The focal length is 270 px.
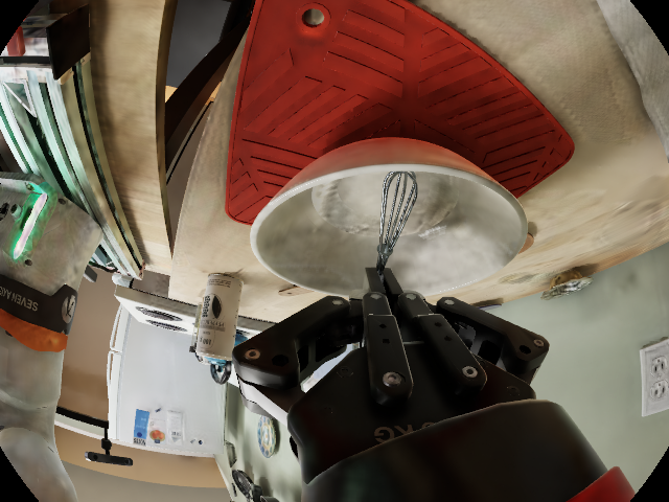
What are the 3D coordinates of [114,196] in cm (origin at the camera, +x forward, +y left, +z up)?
(24.4, 26.9, 6.7)

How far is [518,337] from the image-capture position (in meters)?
0.089

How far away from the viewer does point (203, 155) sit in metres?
0.143

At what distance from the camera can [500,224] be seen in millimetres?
121

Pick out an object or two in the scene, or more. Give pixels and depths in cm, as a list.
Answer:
- whisk (381, 265): 15.3 cm
- white shaker canister (226, 313): 31.5 cm

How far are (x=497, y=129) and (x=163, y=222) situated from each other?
0.383m

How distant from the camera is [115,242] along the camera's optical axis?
0.286 metres

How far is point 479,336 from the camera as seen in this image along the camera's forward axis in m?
0.103

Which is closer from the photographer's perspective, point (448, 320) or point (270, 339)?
point (270, 339)

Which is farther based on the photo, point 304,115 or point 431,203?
point 431,203

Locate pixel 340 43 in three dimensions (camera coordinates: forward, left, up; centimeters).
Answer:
(8.1, -0.2, 7.9)

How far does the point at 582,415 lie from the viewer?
0.237 meters

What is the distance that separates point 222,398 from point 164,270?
3.983 feet

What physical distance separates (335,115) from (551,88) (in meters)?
0.111

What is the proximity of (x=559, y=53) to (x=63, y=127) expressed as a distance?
0.312m

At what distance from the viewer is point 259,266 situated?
302 millimetres

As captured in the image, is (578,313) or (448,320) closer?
(448,320)

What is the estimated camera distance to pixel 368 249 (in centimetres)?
19.6
